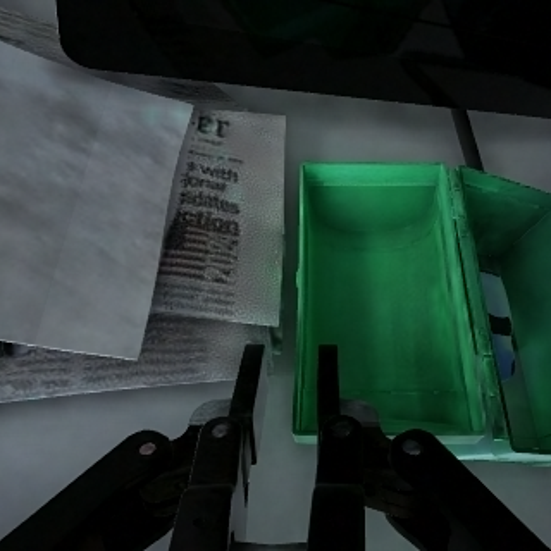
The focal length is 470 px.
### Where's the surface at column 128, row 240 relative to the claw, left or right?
left

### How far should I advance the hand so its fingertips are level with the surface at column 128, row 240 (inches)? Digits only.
1.4

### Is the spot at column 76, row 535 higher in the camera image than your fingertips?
no

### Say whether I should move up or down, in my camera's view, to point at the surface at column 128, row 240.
up

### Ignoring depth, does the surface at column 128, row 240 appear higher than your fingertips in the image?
yes

